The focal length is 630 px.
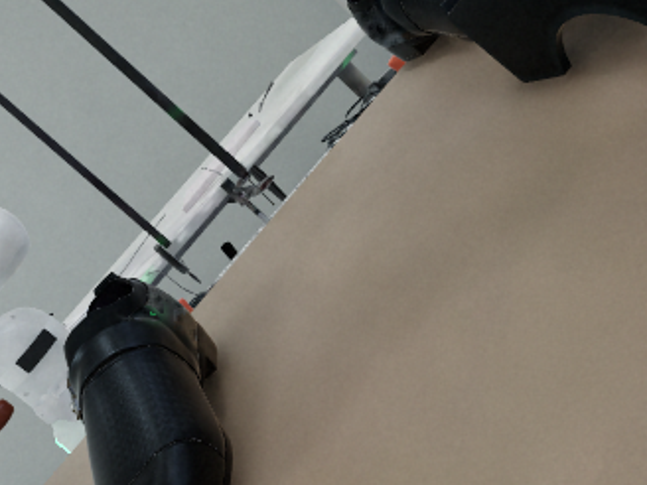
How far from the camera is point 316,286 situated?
0.431 metres

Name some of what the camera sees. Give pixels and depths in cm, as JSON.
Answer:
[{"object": "black shoe", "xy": [131, 450], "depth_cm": 31.5}]

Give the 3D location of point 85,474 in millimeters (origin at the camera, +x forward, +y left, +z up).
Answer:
(523, 205, -199)

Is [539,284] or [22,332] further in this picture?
[22,332]

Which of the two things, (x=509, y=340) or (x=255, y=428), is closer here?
(x=509, y=340)

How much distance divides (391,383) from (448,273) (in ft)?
0.207

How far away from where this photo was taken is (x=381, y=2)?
59.7cm

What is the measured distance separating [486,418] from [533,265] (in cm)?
7.2

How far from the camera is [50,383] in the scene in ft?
2.589

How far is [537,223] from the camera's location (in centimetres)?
29.3

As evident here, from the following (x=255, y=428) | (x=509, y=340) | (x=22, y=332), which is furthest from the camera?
(x=22, y=332)

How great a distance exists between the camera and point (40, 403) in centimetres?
79.6

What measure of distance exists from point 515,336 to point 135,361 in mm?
206

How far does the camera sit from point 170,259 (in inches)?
47.95

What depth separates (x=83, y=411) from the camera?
1.174 ft

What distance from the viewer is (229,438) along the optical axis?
0.366 m

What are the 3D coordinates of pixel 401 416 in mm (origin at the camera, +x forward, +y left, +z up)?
(266, -29, -69)

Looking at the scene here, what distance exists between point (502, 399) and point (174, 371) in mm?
197
